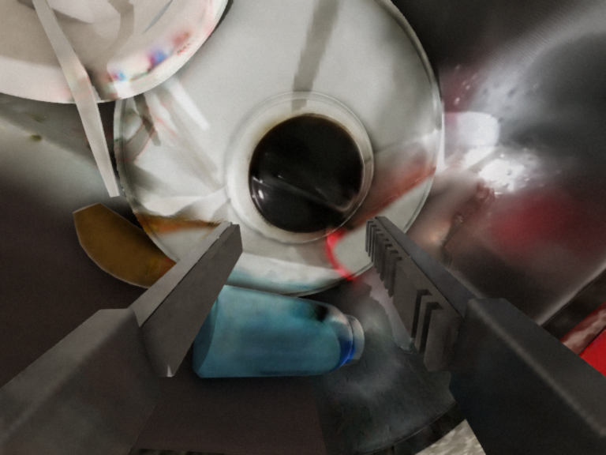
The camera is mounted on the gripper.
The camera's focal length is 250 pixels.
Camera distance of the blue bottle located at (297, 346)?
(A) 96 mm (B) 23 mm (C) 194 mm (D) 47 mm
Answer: C
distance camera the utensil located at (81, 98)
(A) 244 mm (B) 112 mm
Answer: B
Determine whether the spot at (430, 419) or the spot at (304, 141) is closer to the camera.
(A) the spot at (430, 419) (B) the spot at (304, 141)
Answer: B
